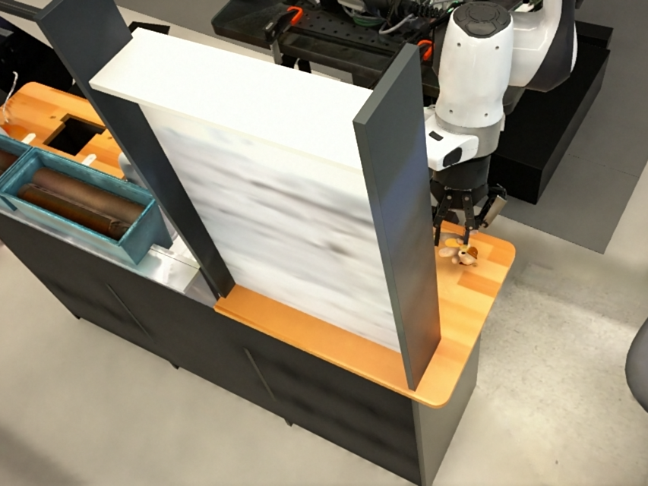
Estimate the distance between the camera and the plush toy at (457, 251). around 99.9 cm
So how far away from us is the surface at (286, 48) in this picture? around 119.2 cm
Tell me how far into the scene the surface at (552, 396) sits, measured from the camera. around 146.3 cm
